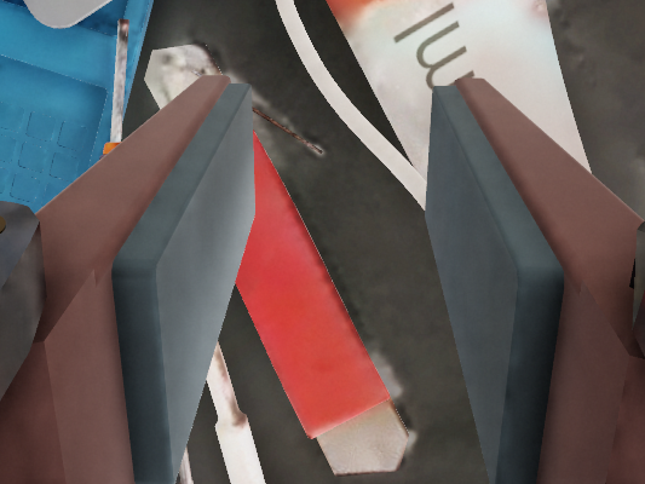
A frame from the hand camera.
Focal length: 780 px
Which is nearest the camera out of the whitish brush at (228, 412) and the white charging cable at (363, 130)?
white charging cable

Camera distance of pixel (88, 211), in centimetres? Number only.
6.0

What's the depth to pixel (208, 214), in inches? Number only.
2.9

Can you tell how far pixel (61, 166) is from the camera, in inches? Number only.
7.9

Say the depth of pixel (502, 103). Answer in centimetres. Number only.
9.3

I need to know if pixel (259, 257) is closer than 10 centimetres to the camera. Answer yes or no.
no

